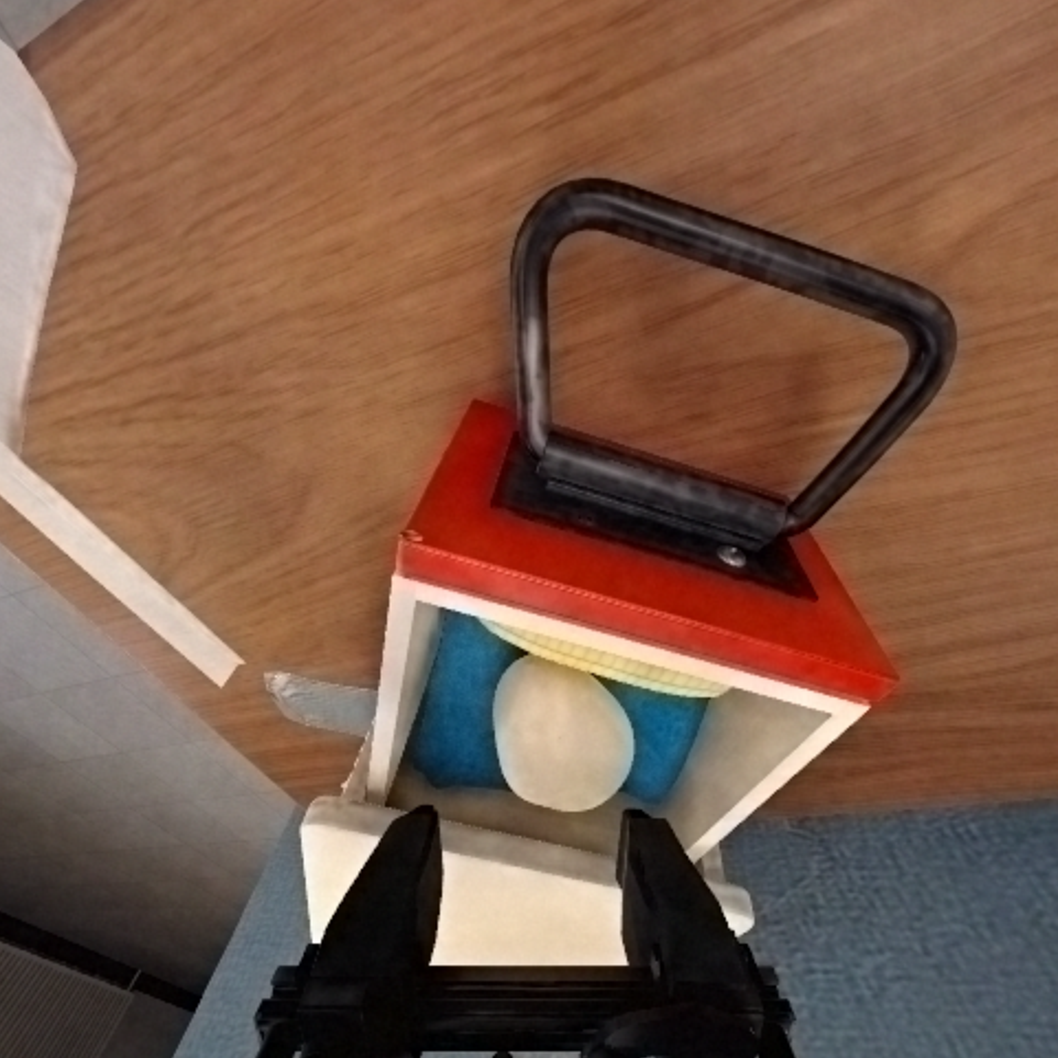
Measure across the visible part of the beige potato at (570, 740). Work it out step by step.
True size ≈ 4.5 cm
Edges: (492, 715), (631, 761)
Size in the image = √((631 − 492)² + (761 − 715)²) = 146 px
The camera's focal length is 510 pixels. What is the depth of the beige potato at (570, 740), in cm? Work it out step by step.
Distance = focal length × true size / size in the image = 510 × 4.5 / 146 = 15.7 cm
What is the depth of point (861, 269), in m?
0.103
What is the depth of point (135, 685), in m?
1.438
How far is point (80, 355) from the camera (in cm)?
17.2
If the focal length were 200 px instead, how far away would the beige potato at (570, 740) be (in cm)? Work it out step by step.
Distance = focal length × true size / size in the image = 200 × 4.5 / 146 = 6.2 cm
